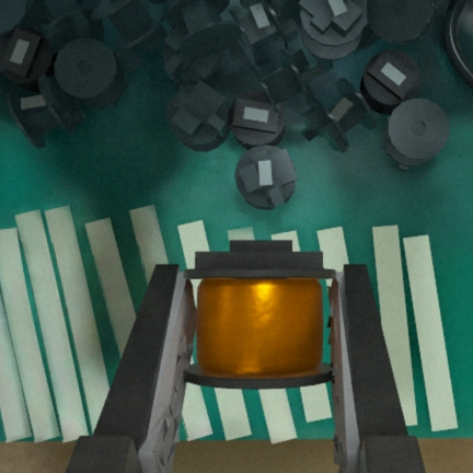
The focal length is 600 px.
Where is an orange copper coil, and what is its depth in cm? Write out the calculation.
Location: (268, 348)
Opposite edges: (195, 314), (322, 314)
Size in pixels = 322 − 195 = 127 px
Real size ≈ 2.2 cm
Depth = focal length × real size ÷ size in pixels = 600 × 2.2 ÷ 127 = 10.4 cm
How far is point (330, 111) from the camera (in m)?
0.299
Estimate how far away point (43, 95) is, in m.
0.292
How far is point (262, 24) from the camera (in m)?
0.295
